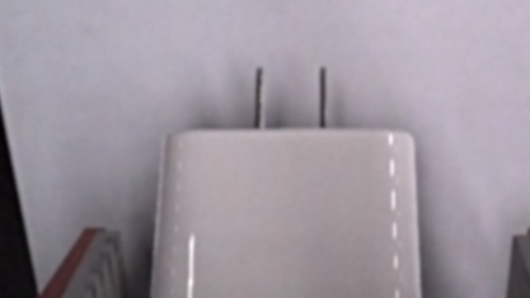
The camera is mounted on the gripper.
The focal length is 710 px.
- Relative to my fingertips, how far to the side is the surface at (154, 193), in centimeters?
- 4 centimeters to the left to line up with the surface at (154, 193).
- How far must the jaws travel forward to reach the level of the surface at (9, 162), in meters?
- 0.31 meters ahead.
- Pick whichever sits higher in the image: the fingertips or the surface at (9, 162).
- In the image, the surface at (9, 162) appears higher than the fingertips.
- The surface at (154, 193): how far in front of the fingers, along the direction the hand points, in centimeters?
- 2 centimeters in the pointing direction.
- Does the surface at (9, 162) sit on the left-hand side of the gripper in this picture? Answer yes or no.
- Yes.
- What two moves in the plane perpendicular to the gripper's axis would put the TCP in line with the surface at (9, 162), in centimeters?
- To center the surface at (9, 162) on the tool axis, the gripper moves 22 centimeters to the left and 15 centimeters down.
